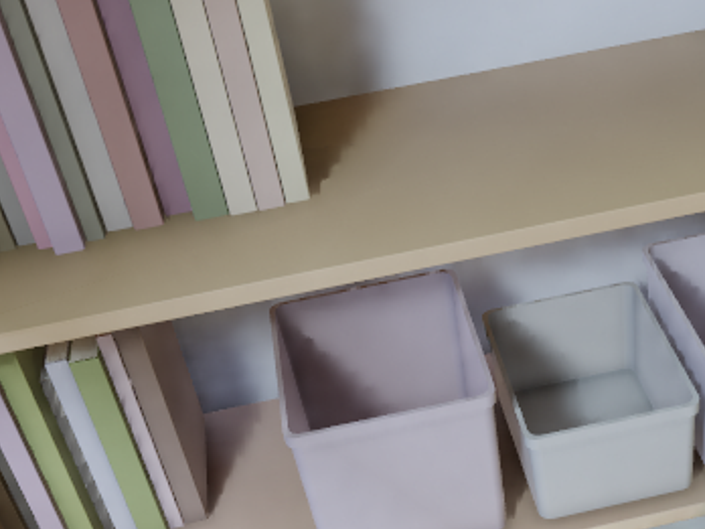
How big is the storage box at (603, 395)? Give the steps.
True size ≈ 19.1 cm
Endpoints: (506, 417), (688, 377)
Apparent size = √((688 − 506)² + (417 − 377)²) = 186 px
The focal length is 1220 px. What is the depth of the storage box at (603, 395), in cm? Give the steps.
Distance from the camera = focal length × true size ÷ apparent size = 1220 × 19.1 ÷ 186 = 125.3 cm
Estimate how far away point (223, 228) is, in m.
1.014
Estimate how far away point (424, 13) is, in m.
1.154
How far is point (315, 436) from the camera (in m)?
1.060
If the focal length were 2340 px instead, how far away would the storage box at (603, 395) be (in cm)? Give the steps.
Distance from the camera = focal length × true size ÷ apparent size = 2340 × 19.1 ÷ 186 = 240.3 cm
